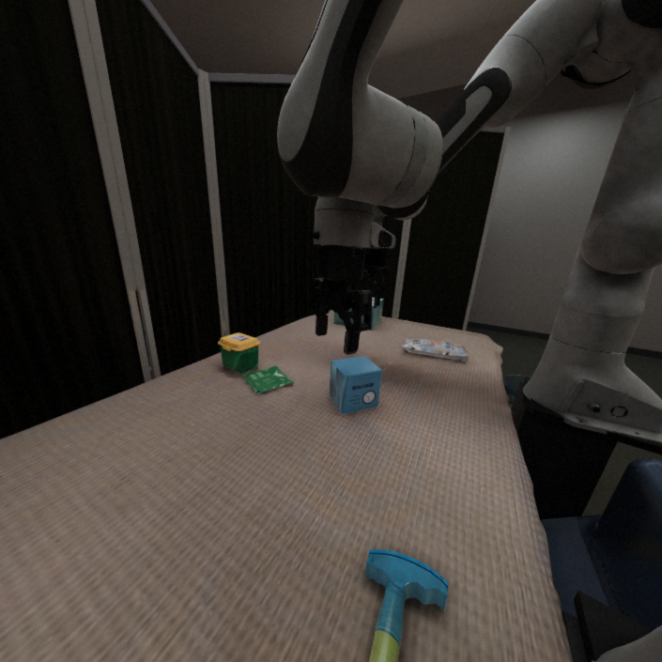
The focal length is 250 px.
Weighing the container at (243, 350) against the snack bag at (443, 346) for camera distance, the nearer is the container.
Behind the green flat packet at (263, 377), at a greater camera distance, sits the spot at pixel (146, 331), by 285 millimeters.
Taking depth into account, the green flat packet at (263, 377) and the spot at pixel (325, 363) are 174 millimeters apart.
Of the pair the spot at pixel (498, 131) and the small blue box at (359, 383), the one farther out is the spot at pixel (498, 131).
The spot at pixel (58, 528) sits 279 millimeters from the camera.
